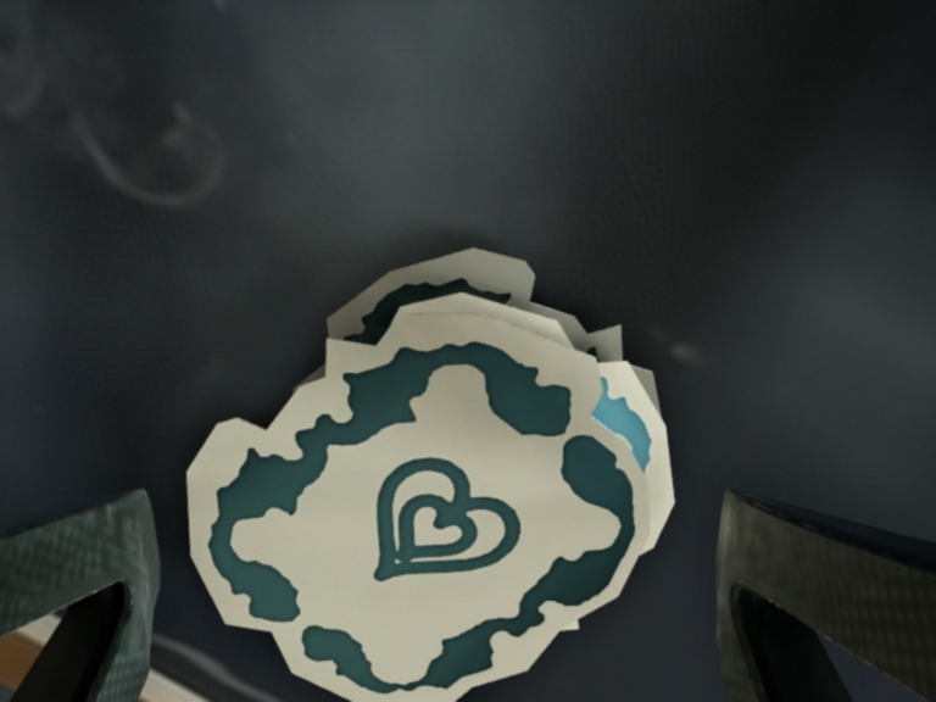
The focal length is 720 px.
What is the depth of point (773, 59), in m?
0.092
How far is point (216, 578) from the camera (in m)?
0.106
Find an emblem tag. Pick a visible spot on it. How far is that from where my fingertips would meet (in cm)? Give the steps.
Where the fingertips would meet: at (430, 539), depth ≈ 9.1 cm
Emblem tag: at (480, 528), depth ≈ 10.4 cm
Ahead = object depth - fingertip depth = 10.4 - 9.1 = 1.3 cm
Right of the fingertips ≈ 0.7 cm
Down from the fingertips ≈ 0.2 cm
Total distance = sqrt(ahead^2 + right^2 + down^2) = sqrt(1.3^2 + 0.7^2 + 0.2^2) = 1.5 cm
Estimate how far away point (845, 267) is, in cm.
10.0
